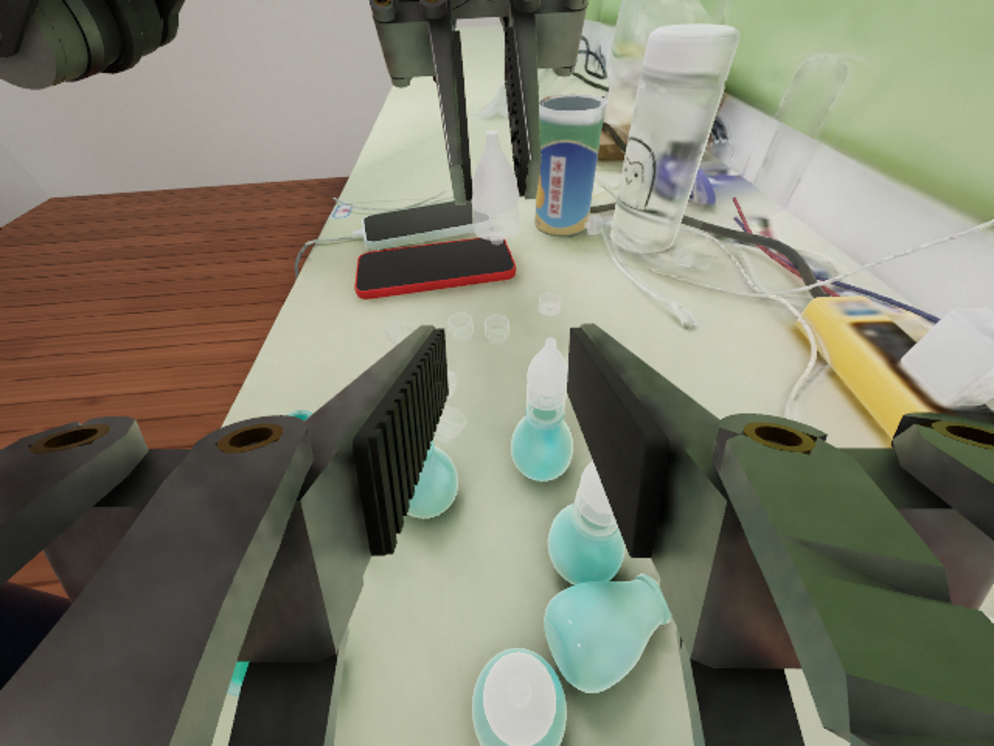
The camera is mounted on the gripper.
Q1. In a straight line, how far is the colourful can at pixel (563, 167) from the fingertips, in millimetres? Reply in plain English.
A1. Straight-line range from the fingertips to the colourful can at pixel (563, 167): 336 millimetres.

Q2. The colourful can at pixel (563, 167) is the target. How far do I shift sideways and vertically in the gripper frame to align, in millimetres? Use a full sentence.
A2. The alignment correction needed for the colourful can at pixel (563, 167) in the tool frame is 55 millimetres to the right and 95 millimetres up.

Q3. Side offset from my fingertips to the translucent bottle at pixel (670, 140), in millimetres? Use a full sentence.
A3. Measured left/right from the fingertips, the translucent bottle at pixel (670, 140) sits 136 millimetres to the right.

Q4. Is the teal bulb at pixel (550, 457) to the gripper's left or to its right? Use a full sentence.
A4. Measured against the claw, the teal bulb at pixel (550, 457) lies right.

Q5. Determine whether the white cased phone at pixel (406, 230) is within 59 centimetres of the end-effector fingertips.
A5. Yes.

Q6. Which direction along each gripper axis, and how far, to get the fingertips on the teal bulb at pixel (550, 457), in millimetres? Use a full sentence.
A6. The TCP reaches the teal bulb at pixel (550, 457) after a tool-frame translation of 25 millimetres to the right, 80 millimetres down and 75 millimetres forward.

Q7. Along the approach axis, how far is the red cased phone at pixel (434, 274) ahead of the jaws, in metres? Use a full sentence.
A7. The forward offset of the red cased phone at pixel (434, 274) from the gripper's fingertips along the approach axis is 0.275 metres.

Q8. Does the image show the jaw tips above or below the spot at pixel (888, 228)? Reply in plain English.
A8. In the image, the jaw tips are below the spot at pixel (888, 228).

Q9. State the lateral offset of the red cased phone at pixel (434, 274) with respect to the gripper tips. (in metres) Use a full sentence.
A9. Compared with the fingertips, the red cased phone at pixel (434, 274) sits off to the side by 0.070 metres to the left.

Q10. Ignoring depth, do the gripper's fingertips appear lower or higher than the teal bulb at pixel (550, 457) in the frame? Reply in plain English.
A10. The gripper's fingertips are higher in the frame.

